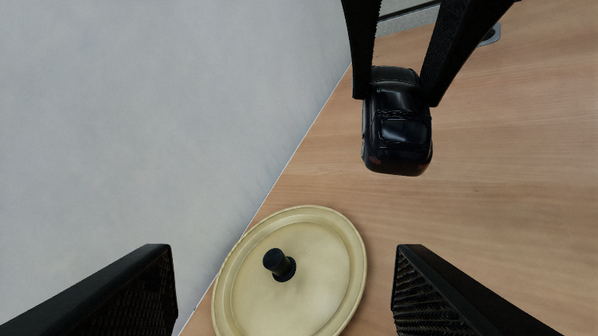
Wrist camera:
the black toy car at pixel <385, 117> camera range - 116mm
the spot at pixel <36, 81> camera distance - 214mm
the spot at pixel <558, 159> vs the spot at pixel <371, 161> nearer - The spot at pixel <371, 161>
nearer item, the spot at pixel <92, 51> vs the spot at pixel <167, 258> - The spot at pixel <167, 258>
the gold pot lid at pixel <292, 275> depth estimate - 284mm
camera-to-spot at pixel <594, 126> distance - 275mm
